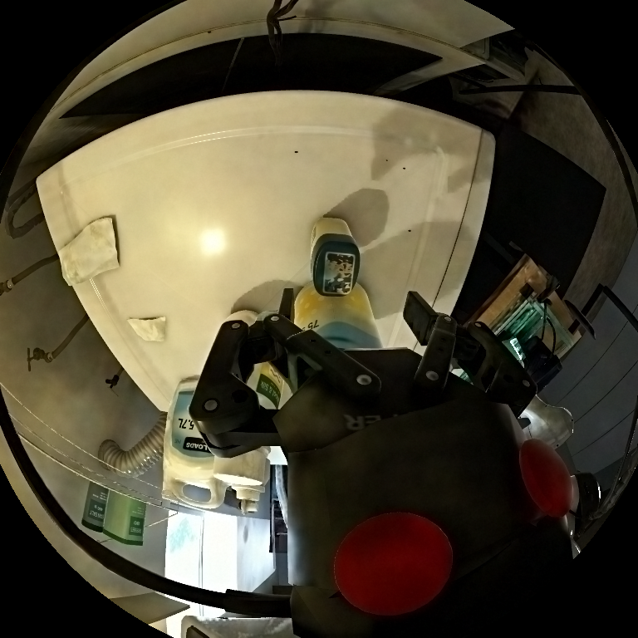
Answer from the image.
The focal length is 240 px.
How much greater is the camera distance to the small cream sheet at (147, 334) than to pixel (238, 184)?
(A) 13.0 cm
(B) 18.8 cm
-> A
Measure how far the small cream sheet at (147, 334) and the small tub at (319, 231) are from each other.
(A) 107.8 cm
(B) 74.3 cm
(C) 35.3 cm
(D) 51.2 cm
-> C
How far does the curled cream sheet at (100, 253) lie from the point of view of this shot?
(A) 33.8 cm
(B) 47.8 cm
(C) 23.9 cm
-> C
How much extra distance from the camera does pixel (177, 285) have compared with the small tub at (319, 231)?
(A) 8.0 cm
(B) 14.7 cm
(C) 26.8 cm
(D) 4.4 cm
-> A
For this image, determine the depth of pixel (284, 314).
(A) 12.4 cm
(B) 6.3 cm
(C) 47.3 cm
(D) 24.2 cm
-> A
Tell me the distance from the camera to pixel (470, 274).
(A) 93.1 cm
(B) 151.6 cm
(C) 246.9 cm
-> B
